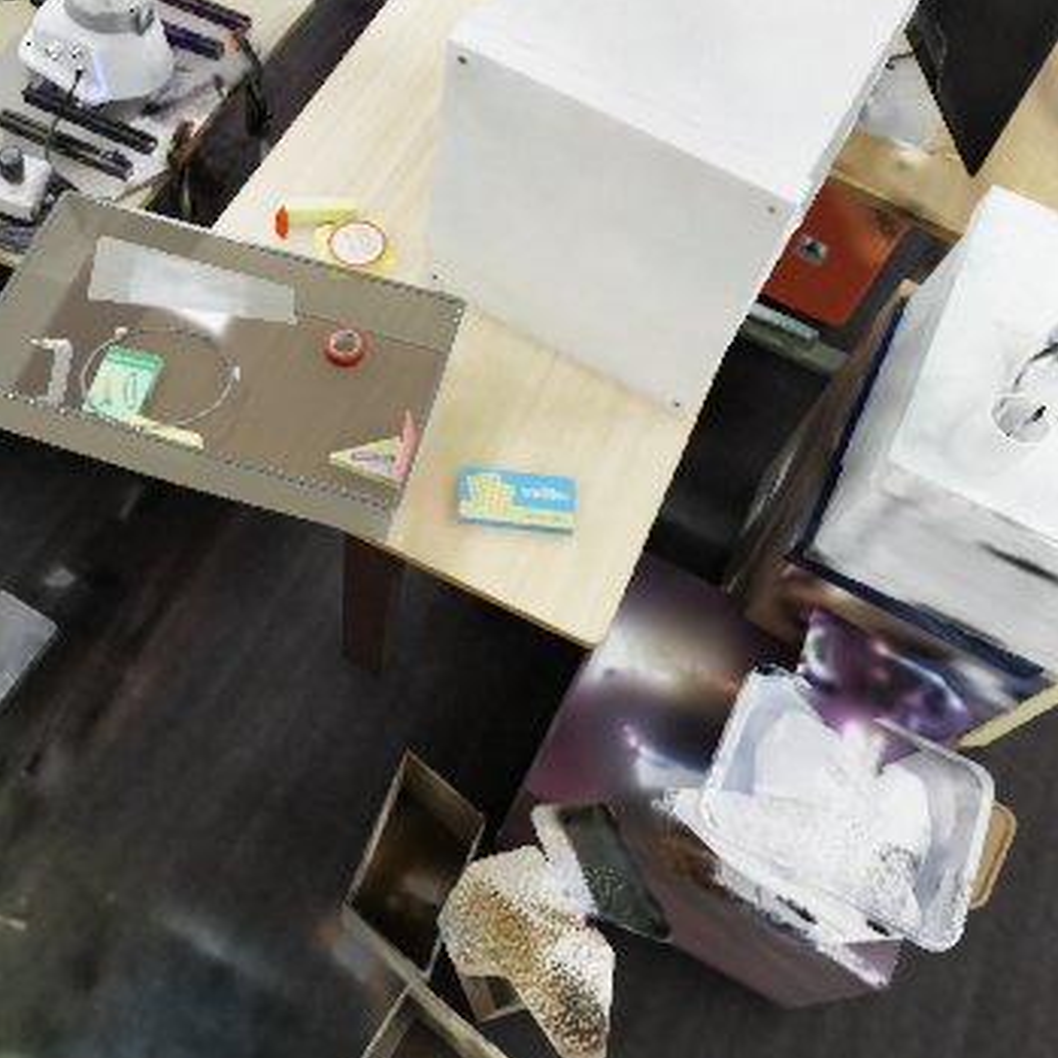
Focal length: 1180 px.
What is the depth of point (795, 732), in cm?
159.5
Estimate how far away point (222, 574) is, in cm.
223.0
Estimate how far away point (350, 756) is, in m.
2.07
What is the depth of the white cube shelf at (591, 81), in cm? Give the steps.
Actual size ≈ 39.8 cm
Edge pixels: (467, 16), (813, 199)
Size in the image = sqrt((813 - 467)^2 + (199 - 16)^2) = 391 px
Distance from the camera = focal length * actual size / size in the image = 1180 * 39.8 / 391 = 120.1 cm
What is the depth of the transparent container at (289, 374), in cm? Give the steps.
Actual size ≈ 30.7 cm
Edge pixels: (170, 481), (238, 236)
Size in the image = sqrt((238 - 170)^2 + (481 - 236)^2) = 254 px
Distance from the camera = focal length * actual size / size in the image = 1180 * 30.7 / 254 = 142.6 cm
